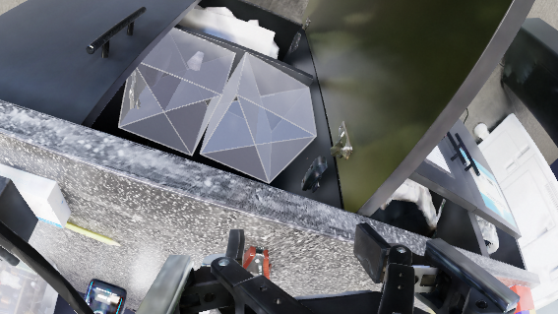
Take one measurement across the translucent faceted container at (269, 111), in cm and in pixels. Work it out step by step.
Real size ≈ 21.0 cm
Edge pixels: (241, 171), (288, 75)
Apparent size = √((288 − 241)² + (171 − 75)²) = 107 px
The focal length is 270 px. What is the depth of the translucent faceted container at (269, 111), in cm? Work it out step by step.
Depth = focal length × real size ÷ apparent size = 270 × 21.0 ÷ 107 = 53.0 cm
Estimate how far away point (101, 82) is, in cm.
26.0
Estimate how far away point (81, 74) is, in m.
0.256
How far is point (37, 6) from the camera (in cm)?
31.8
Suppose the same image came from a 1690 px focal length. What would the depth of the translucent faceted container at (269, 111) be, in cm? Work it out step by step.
Depth = focal length × real size ÷ apparent size = 1690 × 21.0 ÷ 107 = 331.7 cm
